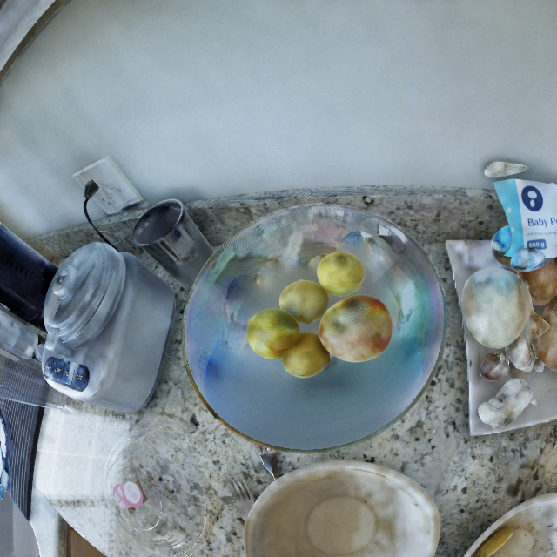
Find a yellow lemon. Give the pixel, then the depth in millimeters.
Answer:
[351,273], 309 millimeters

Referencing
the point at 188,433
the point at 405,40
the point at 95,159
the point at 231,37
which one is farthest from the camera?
the point at 95,159

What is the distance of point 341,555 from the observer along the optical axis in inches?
7.95

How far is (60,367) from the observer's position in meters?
0.29

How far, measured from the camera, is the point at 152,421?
0.36 m

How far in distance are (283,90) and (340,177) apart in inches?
5.53

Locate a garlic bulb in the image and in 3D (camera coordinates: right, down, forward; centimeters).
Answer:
(492, 410), at (22.7, 14.0, 20.6)

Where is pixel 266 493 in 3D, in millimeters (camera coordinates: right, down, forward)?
(-12, 218, 220)

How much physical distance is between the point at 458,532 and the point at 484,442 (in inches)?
4.76

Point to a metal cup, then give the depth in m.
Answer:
(162, 230), 0.431 m

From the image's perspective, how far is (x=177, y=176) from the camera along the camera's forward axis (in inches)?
15.20

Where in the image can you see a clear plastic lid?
[180, 508]

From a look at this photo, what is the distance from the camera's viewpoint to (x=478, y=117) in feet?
0.70

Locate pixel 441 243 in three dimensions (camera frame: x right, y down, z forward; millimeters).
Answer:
(259, -56, 382)

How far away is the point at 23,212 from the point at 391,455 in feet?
3.24

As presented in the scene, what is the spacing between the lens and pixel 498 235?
0.930ft

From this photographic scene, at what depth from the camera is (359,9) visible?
0.15 meters

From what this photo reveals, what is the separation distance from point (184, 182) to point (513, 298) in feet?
1.53

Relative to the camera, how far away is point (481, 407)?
219mm

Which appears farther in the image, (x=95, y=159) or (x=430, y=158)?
(x=95, y=159)

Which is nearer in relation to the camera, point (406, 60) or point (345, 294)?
point (406, 60)

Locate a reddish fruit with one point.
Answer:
(366,332)
